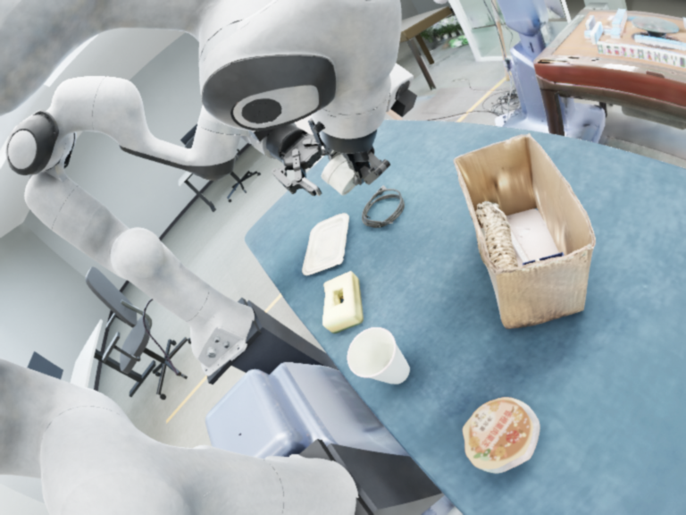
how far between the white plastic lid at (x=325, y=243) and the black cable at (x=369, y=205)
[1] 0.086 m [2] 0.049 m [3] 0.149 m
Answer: [3]
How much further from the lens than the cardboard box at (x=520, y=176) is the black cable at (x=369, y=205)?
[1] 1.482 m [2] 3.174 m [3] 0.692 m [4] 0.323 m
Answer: [4]
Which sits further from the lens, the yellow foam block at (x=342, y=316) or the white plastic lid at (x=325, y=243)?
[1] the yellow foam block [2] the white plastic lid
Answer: [2]
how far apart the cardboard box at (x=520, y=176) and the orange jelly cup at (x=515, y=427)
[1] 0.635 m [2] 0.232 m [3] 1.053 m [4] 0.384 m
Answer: [4]
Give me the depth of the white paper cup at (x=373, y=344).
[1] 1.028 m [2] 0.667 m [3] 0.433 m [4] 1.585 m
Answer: [3]
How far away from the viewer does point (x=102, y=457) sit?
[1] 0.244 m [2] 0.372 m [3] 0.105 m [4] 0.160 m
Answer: [3]
